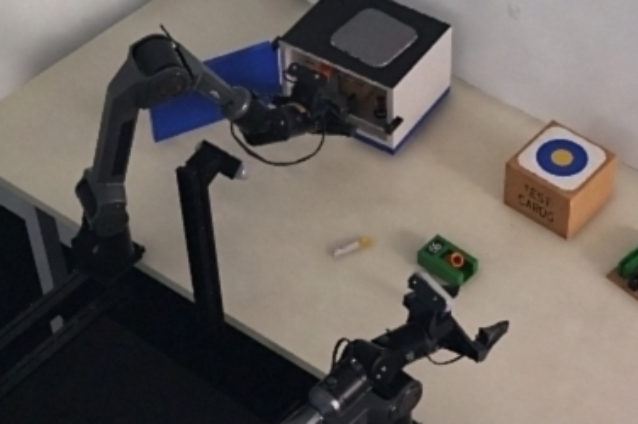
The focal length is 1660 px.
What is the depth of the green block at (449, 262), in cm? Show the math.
Actual size ≈ 9.8 cm
Endpoints: (423, 246), (471, 277)
Size in the image = √((471 - 423)² + (277 - 246)²) = 57 px
Depth = focal length · actual size / size in the image = 1660 · 9.8 / 57 = 285.4 cm
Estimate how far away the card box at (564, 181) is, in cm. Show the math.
Actual size ≈ 18.6 cm
Endpoints: (515, 153), (602, 203)
Size in the image = √((602 - 515)² + (203 - 153)²) = 100 px
Depth = focal length · actual size / size in the image = 1660 · 18.6 / 100 = 308.8 cm
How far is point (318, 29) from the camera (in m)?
2.986
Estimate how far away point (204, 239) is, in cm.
242.1
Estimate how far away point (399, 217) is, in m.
2.924
